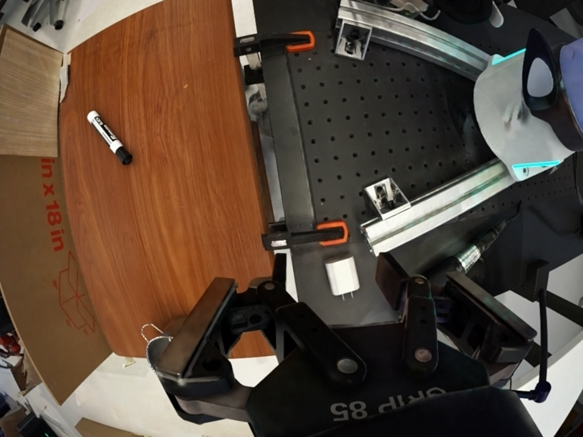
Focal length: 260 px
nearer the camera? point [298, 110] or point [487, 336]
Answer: Point [487, 336].
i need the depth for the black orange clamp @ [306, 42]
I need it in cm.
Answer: 29.4 centimetres.
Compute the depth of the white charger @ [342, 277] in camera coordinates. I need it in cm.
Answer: 33.0 centimetres.
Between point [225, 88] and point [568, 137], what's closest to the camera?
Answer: Point [568, 137].
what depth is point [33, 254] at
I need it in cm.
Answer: 24.8 centimetres.
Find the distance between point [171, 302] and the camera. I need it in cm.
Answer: 34.5 centimetres.
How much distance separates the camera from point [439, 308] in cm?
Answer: 11.2 centimetres.
